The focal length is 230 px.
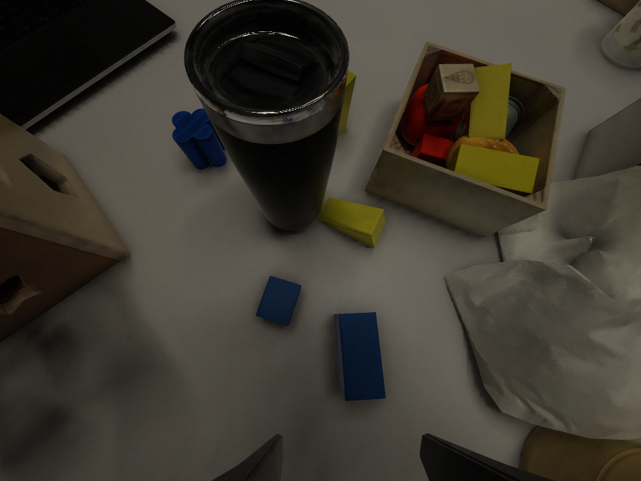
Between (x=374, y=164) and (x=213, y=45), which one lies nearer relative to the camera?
(x=213, y=45)

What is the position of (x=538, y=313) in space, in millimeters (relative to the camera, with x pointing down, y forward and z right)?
(55, 169, 159)

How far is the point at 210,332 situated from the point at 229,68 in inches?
7.47

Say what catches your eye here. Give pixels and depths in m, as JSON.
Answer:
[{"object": "yellow block", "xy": [368, 219], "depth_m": 0.212}, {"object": "blue block", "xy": [355, 340], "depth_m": 0.171}, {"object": "white crumpled plastic bag", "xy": [562, 380], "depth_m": 0.154}, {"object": "black tumbler", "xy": [295, 155], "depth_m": 0.115}]

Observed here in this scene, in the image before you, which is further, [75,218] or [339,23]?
[339,23]

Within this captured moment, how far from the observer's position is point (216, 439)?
0.171 meters

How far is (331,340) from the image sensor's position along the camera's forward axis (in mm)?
198

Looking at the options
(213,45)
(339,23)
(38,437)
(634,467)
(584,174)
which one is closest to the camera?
(213,45)

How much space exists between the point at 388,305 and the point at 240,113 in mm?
186

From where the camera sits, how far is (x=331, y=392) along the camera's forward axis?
0.607 feet

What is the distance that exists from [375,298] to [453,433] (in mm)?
120

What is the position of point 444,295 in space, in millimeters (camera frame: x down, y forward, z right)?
(53, 215, 115)

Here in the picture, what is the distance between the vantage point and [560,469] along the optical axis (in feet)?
0.497

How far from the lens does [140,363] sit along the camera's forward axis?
185 mm

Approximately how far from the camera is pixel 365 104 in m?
0.283

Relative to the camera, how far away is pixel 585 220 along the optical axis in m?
0.204

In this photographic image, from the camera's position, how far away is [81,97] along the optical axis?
26.8 centimetres

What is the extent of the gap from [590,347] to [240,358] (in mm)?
249
